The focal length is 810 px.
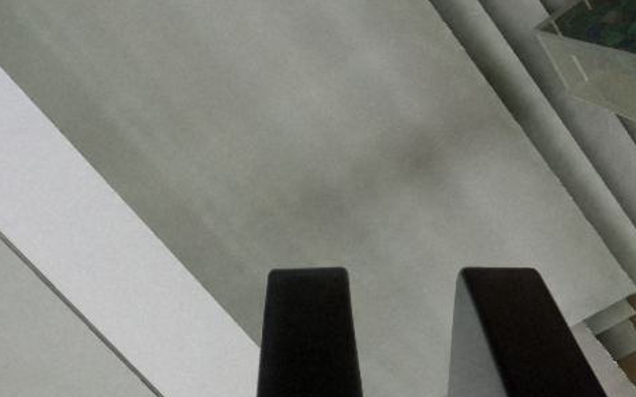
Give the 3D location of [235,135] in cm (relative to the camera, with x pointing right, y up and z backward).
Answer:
(-2.7, 2.0, -26.2)

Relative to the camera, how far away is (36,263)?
0.14 metres

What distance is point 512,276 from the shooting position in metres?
0.07

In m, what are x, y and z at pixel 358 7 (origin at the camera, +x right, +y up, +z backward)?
(0.012, 0.057, -0.241)

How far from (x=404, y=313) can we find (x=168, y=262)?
13.4cm

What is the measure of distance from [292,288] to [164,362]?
9.3cm

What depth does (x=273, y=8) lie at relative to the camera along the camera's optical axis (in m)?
0.24

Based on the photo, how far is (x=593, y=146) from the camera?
0.893 feet

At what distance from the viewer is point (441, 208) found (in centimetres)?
27.1

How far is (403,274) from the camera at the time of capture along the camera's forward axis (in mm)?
283

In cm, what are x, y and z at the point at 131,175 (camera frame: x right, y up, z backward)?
(-6.2, 0.8, -27.0)

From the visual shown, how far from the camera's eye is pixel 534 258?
278 mm

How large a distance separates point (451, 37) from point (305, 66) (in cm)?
4.5

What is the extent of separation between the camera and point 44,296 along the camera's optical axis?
0.14 meters

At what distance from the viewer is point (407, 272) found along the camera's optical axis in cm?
28.3
